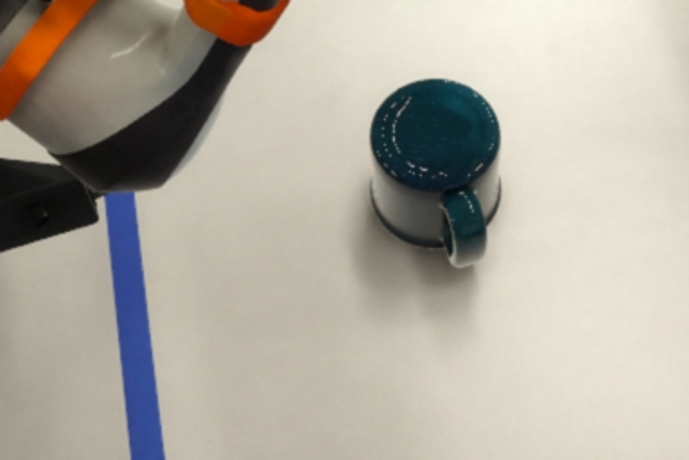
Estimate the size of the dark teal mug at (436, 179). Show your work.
True span ≈ 13.2 cm
Edges: (436, 79), (436, 249)
Apparent span = 249 − 79 = 170 px
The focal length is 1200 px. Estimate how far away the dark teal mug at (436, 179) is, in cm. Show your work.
Distance = focal length × true span / apparent span = 1200 × 13.2 / 170 = 93.2 cm
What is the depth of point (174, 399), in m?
0.872
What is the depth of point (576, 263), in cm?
91.6
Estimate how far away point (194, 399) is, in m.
0.871
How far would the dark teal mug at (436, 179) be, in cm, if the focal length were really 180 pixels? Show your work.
Distance = focal length × true span / apparent span = 180 × 13.2 / 170 = 14.0 cm
